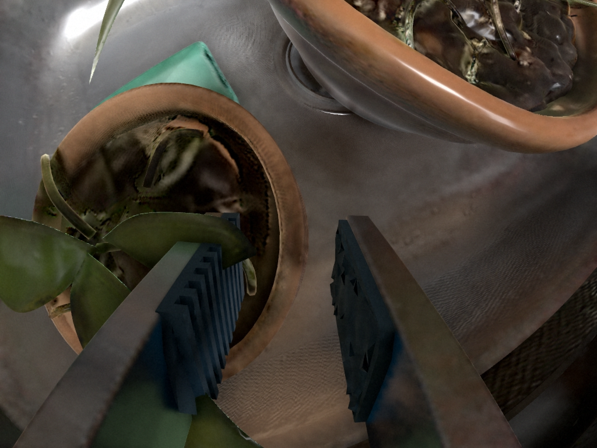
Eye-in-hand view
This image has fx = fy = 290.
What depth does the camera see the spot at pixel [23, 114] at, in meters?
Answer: 0.136 m
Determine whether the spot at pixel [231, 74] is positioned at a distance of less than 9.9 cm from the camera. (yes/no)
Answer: No
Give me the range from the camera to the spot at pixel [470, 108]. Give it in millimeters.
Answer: 69 mm
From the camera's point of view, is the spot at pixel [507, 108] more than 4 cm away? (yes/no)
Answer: Yes
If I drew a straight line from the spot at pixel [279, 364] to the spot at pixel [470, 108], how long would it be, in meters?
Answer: 0.129 m
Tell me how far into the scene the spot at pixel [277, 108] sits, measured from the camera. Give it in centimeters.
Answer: 17.9 cm
